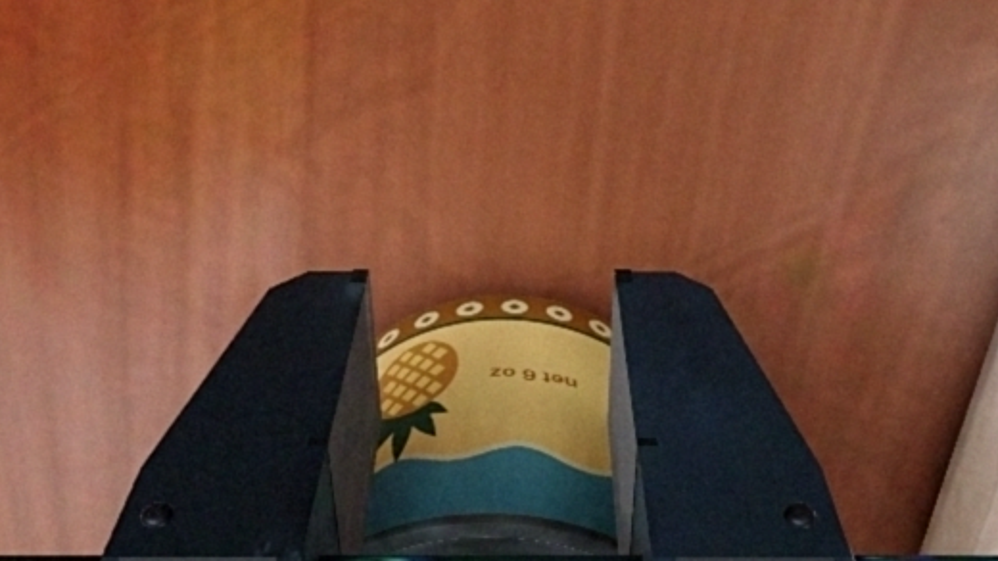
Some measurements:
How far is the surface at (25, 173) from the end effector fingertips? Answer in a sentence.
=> Distance from the claw tips to the surface at (25, 173) is estimated at 8.3 centimeters.
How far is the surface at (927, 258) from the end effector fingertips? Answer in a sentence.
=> Distance from the claw tips to the surface at (927, 258) is estimated at 7.7 centimeters.
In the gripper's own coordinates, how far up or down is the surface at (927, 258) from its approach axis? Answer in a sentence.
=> The up/down move of the end effector in its own frame that lines it up with the surface at (927, 258) is 1.0 centimeters down.
